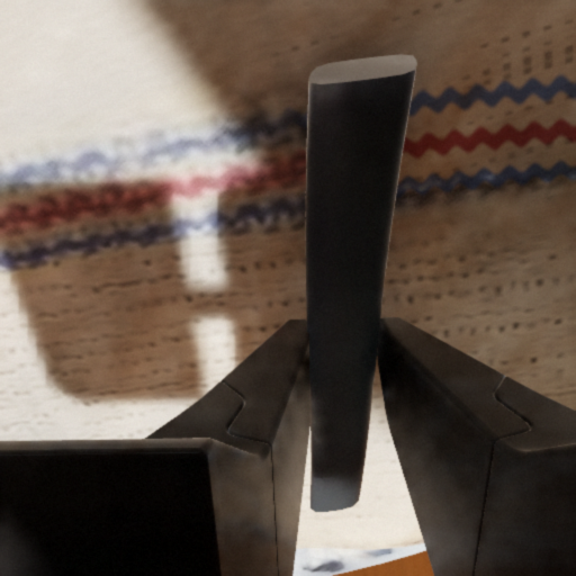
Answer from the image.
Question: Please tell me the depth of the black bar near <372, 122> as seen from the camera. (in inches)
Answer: Maybe 2.9 in.

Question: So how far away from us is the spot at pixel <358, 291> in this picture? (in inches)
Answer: 3.6 in or so.

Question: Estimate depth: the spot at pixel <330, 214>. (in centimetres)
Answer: That's 8.2 cm.

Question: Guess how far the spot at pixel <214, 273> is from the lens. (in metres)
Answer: Somewhere near 0.132 m.

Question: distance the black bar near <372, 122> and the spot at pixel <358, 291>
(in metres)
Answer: Looks like 0.030 m.

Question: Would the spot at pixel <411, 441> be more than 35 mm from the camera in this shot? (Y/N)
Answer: Y

